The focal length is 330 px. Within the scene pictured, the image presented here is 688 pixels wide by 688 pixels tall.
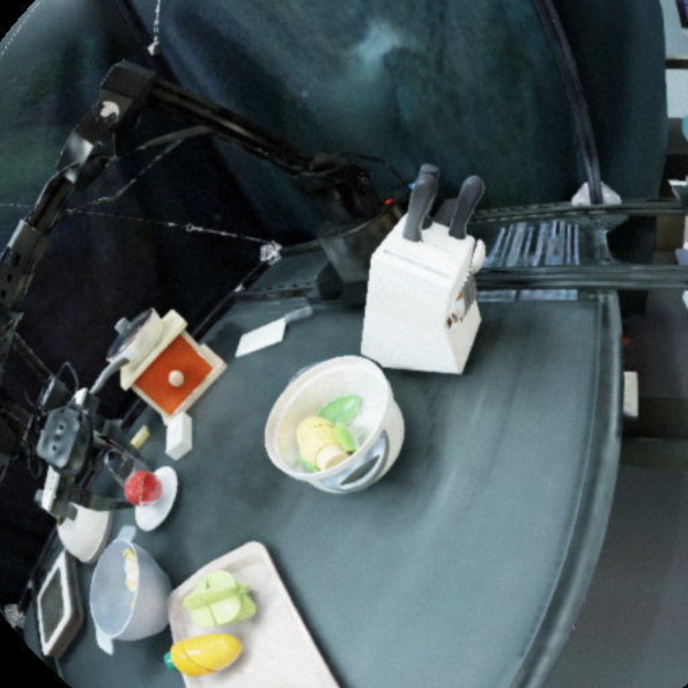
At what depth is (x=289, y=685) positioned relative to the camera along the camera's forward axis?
144 millimetres

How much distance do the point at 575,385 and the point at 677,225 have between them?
69.0 centimetres

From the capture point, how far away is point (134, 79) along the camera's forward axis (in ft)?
0.607

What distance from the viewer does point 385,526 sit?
0.221 m

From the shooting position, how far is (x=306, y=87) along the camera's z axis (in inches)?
19.00

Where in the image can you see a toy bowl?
(152, 614)

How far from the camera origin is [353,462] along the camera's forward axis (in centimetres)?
21.8

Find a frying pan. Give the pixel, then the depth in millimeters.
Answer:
(125,360), 423 millimeters

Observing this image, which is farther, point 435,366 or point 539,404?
point 435,366

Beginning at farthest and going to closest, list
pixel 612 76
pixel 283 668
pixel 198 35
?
1. pixel 198 35
2. pixel 612 76
3. pixel 283 668

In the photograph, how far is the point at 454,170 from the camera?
1.627 feet

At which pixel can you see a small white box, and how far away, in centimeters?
(176,430), 43.0 centimeters

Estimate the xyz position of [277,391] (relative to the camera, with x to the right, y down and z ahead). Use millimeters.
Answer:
(-86, 61, 413)

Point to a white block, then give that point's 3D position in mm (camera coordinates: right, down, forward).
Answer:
[422,298], at (59, -34, 238)

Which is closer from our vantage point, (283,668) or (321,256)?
(283,668)

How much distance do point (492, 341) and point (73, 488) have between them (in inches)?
18.71

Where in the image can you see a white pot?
(383,422)

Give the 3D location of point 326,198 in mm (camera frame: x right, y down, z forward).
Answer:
(-27, -201, 419)

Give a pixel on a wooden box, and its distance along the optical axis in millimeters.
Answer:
(177, 356), 482 millimeters

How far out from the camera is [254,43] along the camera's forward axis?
0.408m

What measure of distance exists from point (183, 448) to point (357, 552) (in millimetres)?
306

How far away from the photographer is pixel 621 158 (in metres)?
0.282

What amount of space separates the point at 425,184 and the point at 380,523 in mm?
251
